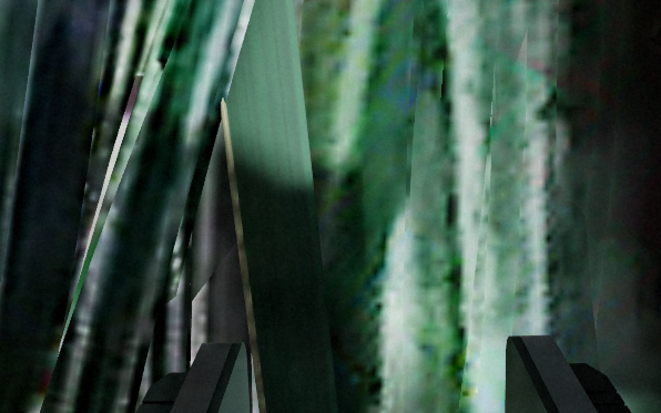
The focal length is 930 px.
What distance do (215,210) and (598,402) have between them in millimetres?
139

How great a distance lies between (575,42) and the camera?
0.794 ft

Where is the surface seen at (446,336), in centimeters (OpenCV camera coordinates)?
(3.2, 3.6, 26.0)

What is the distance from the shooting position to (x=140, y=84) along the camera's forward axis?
0.758ft

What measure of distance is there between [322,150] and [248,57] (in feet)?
0.110

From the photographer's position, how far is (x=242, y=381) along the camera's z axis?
0.494ft

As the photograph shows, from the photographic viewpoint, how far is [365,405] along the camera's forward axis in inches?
10.26

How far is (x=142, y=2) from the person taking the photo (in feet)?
0.740

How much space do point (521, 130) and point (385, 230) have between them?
45 mm

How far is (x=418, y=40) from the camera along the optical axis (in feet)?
0.797

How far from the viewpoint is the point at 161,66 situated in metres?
0.225

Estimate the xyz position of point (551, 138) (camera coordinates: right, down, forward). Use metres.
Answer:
(0.059, -0.018, 0.247)

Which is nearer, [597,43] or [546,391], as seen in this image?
[546,391]

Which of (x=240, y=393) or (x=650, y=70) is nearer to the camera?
(x=240, y=393)

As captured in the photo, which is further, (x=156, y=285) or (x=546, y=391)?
(x=156, y=285)

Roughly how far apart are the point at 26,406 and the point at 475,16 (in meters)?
0.154

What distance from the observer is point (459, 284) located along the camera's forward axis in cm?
25.7

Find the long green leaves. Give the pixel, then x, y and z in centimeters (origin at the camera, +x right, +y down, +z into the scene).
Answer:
(265, 80), at (-1.6, -3.1, 22.8)
